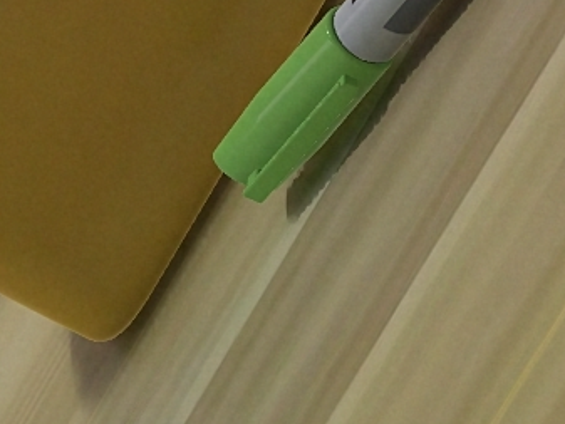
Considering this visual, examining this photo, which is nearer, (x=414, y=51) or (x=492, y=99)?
(x=492, y=99)

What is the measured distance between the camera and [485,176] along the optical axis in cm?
48.9

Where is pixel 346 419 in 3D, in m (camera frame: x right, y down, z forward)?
(0.009, 0.030, 0.491)

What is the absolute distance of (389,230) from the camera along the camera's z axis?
520mm

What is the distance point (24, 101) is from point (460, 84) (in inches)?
5.09

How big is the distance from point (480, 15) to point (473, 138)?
3.7cm

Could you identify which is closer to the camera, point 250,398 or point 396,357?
point 396,357

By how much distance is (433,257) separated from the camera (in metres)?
0.492

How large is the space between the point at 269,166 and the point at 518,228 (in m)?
0.116

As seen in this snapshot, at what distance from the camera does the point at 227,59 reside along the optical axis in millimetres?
634

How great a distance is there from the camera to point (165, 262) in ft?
2.113

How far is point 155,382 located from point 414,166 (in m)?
0.103

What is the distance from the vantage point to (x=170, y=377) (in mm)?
603

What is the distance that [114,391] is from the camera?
638mm

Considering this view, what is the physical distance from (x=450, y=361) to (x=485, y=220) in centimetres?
2.6

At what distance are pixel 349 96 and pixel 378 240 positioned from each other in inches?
1.68

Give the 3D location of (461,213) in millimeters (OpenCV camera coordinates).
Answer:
(25, 0, 490)

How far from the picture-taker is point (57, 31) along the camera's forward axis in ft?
2.063

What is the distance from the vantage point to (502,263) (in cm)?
46.1

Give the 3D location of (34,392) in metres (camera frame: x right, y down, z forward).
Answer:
(-0.051, 0.037, 0.705)
